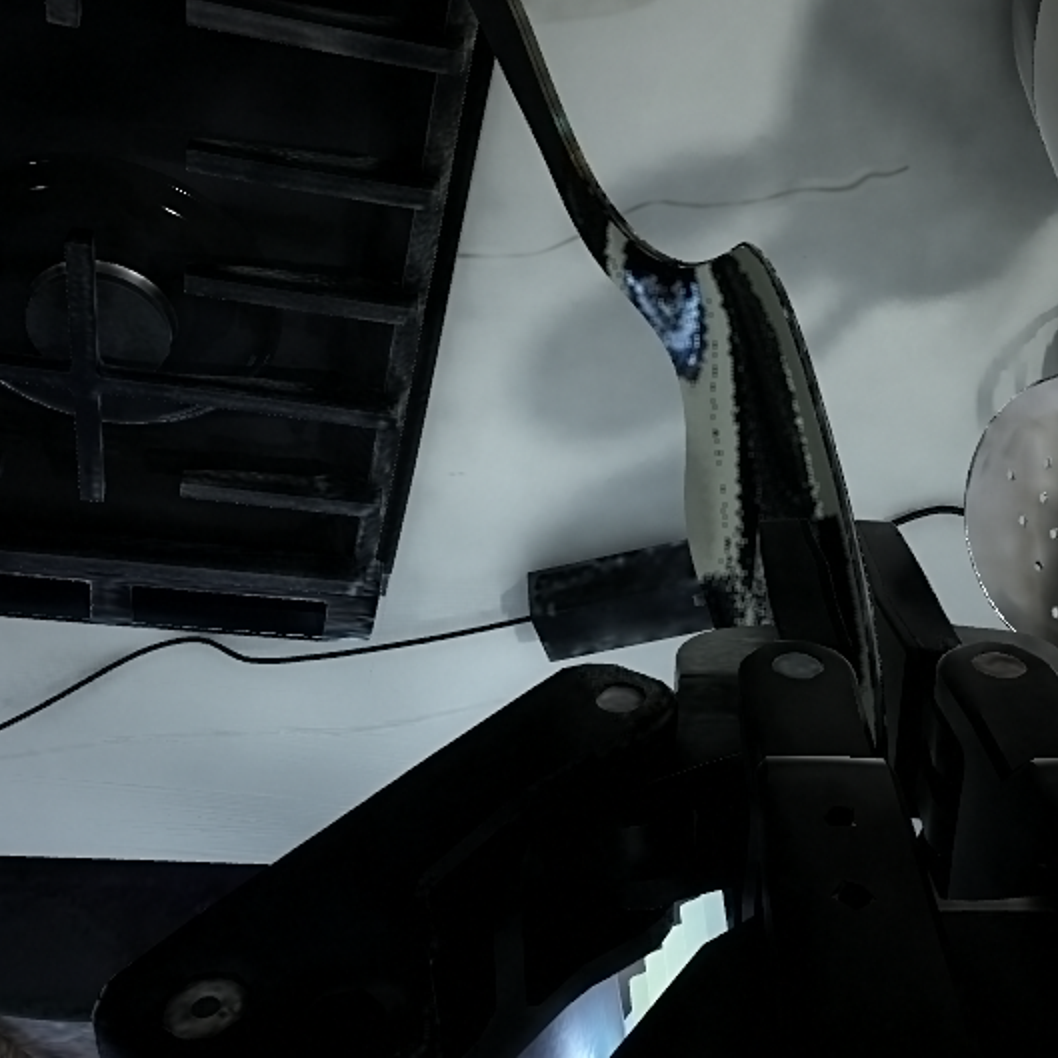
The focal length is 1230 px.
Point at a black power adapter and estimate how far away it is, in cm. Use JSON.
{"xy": [639, 593], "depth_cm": 66.2}
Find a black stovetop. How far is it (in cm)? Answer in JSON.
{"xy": [427, 203], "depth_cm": 46.8}
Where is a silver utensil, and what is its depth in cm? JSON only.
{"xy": [769, 451], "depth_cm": 18.4}
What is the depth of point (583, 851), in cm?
12.4
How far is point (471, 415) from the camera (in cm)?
59.6
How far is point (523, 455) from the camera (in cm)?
62.0
